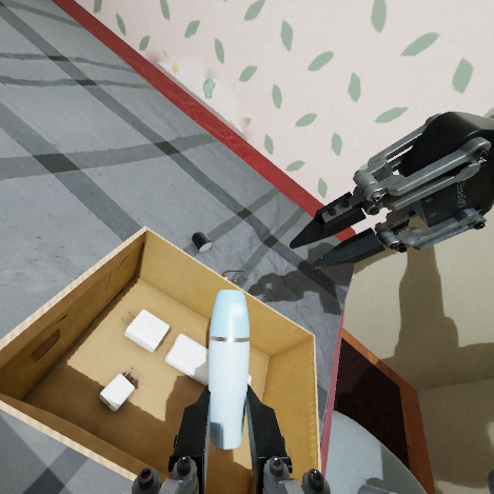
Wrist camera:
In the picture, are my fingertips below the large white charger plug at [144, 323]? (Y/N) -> Y.
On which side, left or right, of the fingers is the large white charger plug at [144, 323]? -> Should be left.
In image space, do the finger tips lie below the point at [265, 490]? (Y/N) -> N.
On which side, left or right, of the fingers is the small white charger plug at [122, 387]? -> Should be left.
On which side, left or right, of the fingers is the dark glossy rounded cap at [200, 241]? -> Should be left.
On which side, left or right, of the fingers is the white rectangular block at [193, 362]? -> Should be left.
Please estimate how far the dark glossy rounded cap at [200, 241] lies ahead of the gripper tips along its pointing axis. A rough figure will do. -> The dark glossy rounded cap at [200, 241] is 0.32 m ahead.
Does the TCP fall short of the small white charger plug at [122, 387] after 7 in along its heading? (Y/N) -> N
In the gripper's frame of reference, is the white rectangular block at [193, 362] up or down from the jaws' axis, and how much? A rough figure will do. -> For the arm to point straight at the white rectangular block at [193, 362], its up/down shift in the gripper's own frame is 0.08 m down.
